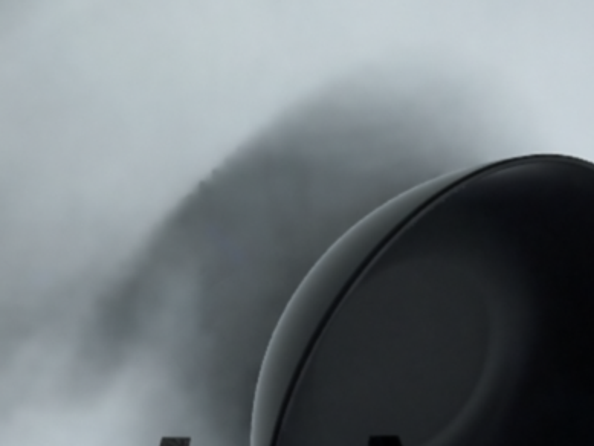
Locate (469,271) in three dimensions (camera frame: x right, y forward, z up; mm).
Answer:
(68, 223, -19)

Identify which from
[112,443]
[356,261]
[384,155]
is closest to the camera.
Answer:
[356,261]

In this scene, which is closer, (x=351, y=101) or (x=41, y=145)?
(x=41, y=145)

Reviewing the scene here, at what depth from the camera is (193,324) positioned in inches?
7.19

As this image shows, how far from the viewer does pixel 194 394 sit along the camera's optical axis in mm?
185

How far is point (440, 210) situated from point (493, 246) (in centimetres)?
3.6

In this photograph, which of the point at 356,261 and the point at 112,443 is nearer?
the point at 356,261

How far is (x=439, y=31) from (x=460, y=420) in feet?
0.526

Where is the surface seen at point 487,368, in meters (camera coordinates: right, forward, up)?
(0.083, 0.238, -0.062)

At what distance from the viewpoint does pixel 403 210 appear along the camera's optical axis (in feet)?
0.458

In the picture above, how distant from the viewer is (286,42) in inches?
6.89

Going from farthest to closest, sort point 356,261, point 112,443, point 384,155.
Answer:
point 384,155 > point 112,443 > point 356,261

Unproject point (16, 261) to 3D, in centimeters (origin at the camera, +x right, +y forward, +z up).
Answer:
(-7.7, 14.7, -1.1)

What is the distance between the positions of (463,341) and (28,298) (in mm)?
166

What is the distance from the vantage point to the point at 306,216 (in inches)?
7.65

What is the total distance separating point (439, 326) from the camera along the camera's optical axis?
0.222 m

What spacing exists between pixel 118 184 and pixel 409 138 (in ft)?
0.345

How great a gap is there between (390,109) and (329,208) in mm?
42

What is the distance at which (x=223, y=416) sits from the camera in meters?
0.190

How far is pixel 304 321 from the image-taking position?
137mm

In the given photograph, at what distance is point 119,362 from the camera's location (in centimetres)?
17.4

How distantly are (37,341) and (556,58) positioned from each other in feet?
0.765
